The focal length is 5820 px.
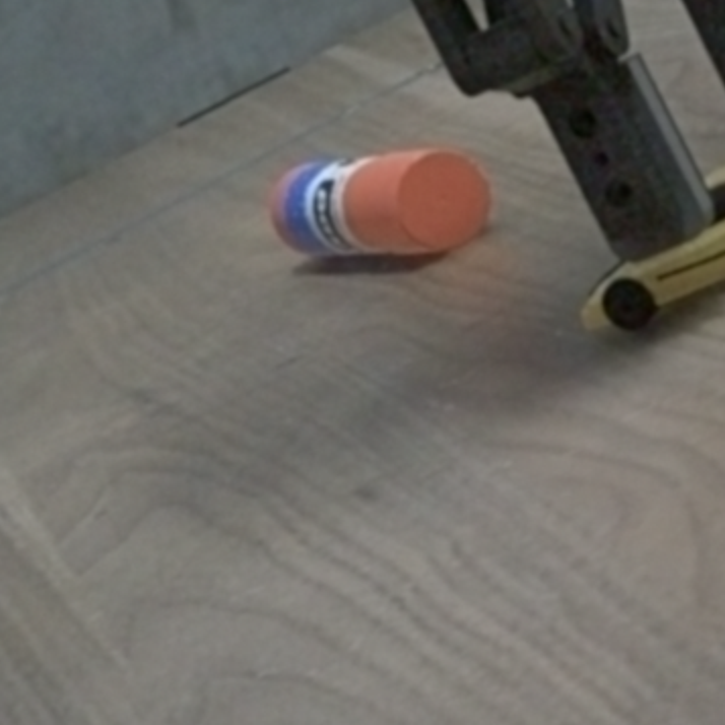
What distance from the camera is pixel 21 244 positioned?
1.919 m

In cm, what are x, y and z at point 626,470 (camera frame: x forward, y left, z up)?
(103.8, -4.7, -1.9)

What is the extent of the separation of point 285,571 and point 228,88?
950mm

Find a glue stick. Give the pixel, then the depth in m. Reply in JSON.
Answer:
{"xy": [325, 214], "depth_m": 1.465}

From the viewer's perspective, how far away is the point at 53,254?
6.041 ft

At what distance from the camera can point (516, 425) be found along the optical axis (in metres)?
1.137

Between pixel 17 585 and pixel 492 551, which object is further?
pixel 17 585

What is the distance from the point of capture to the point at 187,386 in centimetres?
141.1

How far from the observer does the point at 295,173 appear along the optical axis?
1507mm

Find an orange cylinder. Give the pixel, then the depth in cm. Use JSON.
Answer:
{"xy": [445, 191], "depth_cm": 140.9}

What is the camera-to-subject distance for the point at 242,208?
5.615ft

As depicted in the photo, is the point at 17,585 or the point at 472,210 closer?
the point at 17,585

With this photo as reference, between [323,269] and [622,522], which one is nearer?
[622,522]

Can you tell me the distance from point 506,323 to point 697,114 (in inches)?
7.16

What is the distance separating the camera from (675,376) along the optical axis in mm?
1103

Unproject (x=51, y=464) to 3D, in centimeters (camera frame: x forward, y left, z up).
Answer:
(139.9, 7.5, -2.4)

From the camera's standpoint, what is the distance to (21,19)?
2.036 meters

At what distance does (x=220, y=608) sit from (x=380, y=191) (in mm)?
326

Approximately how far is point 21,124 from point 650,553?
1099 millimetres
